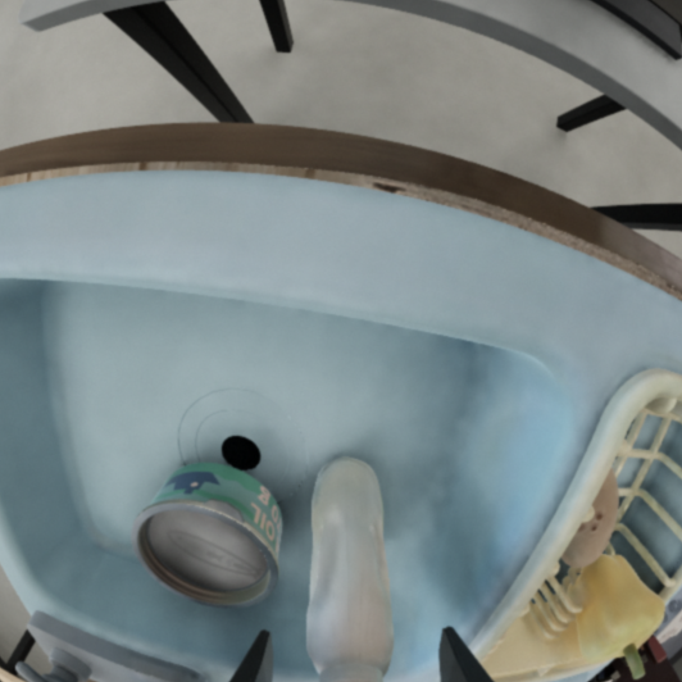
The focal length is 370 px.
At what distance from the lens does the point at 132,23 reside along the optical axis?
8.39 inches

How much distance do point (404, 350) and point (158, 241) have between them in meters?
0.095

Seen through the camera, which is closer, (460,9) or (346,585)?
(346,585)

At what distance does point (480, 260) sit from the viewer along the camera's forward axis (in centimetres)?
7.7

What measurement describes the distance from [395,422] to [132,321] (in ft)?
0.380

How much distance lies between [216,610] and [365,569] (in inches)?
4.65

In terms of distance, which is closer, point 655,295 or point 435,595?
point 655,295

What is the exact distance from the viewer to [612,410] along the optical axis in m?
0.082

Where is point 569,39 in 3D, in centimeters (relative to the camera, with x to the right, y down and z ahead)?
(13.1, -18.3, 13.8)

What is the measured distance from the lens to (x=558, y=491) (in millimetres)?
94

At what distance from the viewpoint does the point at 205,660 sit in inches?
4.76

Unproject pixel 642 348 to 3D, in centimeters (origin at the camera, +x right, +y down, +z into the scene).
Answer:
(8.7, -0.1, 8.2)

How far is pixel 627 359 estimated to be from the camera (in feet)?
0.271

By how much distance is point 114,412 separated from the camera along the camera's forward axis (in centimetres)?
14.5

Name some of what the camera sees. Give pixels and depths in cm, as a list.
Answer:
- yellow bell pepper (621,600): 10.8 cm
- white detergent bottle (349,524): 10.4 cm
- yellow dish rack (530,635): 13.6 cm

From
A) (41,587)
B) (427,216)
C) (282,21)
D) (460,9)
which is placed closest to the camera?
(427,216)

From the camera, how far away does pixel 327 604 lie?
0.279 feet

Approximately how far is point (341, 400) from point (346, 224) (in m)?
0.084
